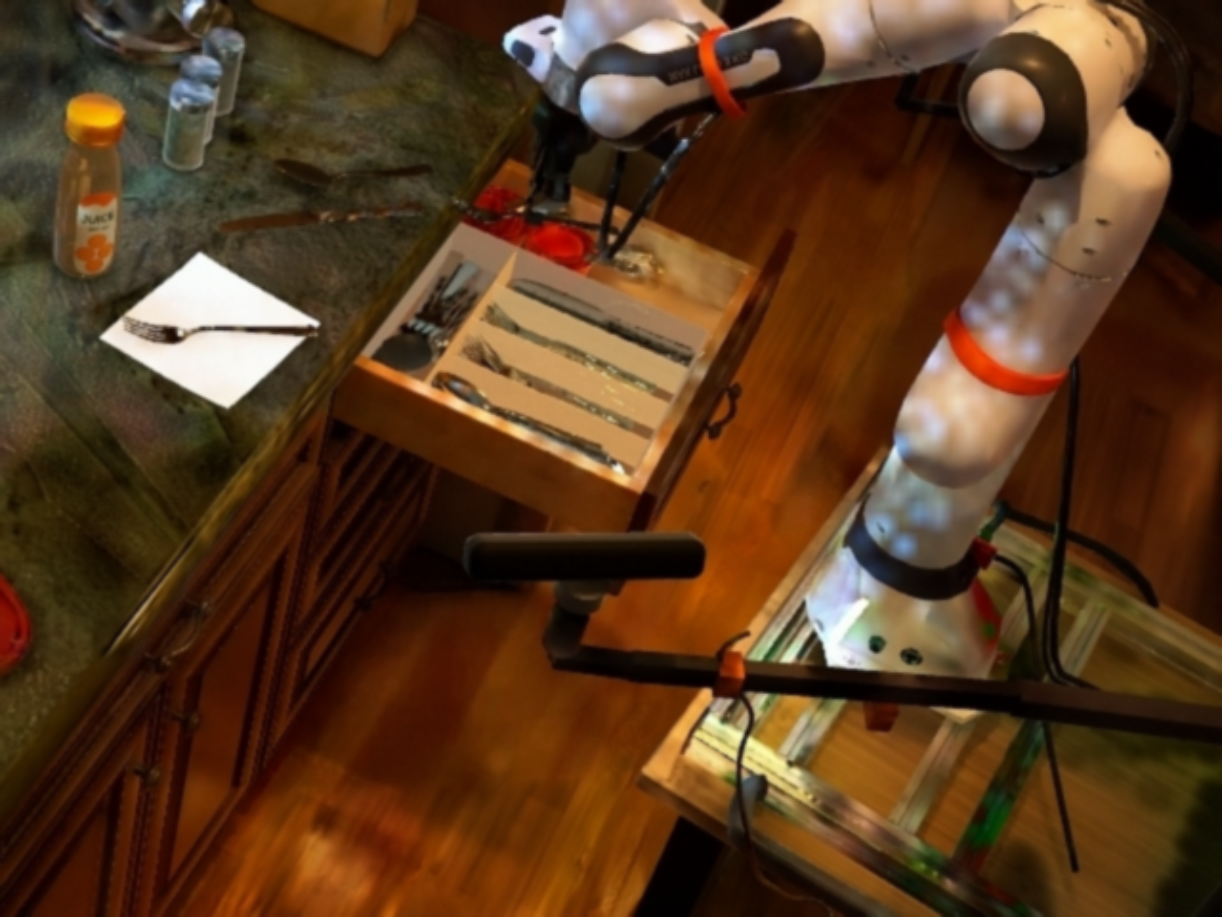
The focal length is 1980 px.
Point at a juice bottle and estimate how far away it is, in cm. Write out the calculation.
Pixel: (83, 167)
Endpoints: (55, 206), (120, 214)
Apparent size = √((120 − 55)² + (214 − 206)²) = 65 px
True size ≈ 6.0 cm
Distance from the camera = focal length × true size / apparent size = 1980 × 6.0 / 65 = 182.8 cm
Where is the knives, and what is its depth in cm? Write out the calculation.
Pixel: (287, 216)
Endpoints: (219, 225), (423, 207)
Apparent size = √((423 − 219)² + (225 − 207)²) = 205 px
True size ≈ 22.3 cm
Distance from the camera = focal length × true size / apparent size = 1980 × 22.3 / 205 = 215.4 cm
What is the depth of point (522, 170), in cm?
239.3
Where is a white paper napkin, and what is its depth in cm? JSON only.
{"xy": [191, 304], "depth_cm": 194.9}
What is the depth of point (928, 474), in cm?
177.9
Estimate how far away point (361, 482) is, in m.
2.363
